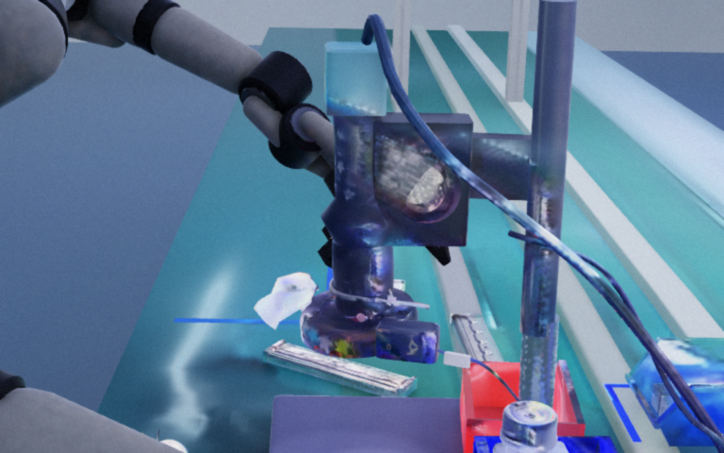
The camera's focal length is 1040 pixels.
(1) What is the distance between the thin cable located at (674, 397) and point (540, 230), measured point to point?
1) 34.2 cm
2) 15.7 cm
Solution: 2
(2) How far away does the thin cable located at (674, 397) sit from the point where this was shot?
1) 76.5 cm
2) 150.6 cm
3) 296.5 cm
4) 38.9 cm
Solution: 1
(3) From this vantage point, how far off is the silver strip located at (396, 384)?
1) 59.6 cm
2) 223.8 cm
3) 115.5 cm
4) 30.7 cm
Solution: 3
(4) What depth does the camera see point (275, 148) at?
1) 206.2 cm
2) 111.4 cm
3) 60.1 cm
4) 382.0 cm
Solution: 2
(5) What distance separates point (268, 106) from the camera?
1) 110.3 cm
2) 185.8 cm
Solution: 1
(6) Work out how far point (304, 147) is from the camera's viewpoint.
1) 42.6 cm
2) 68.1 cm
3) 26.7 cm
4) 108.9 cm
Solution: 4
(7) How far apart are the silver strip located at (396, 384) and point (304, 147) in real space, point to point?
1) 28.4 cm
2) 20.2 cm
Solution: 1
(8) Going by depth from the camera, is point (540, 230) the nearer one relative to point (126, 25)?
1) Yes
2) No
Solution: 1
